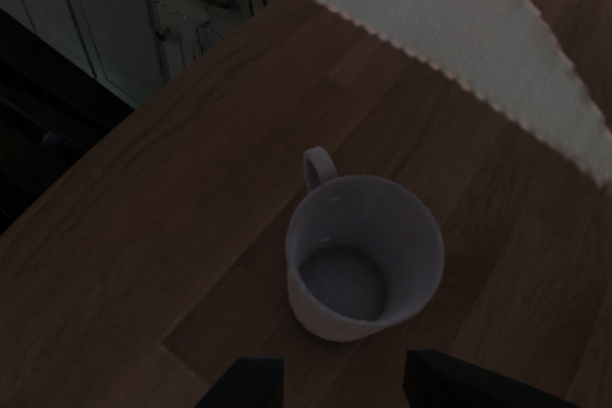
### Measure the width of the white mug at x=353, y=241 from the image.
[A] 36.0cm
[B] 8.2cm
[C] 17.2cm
B

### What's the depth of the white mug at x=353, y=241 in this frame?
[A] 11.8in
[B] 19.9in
A

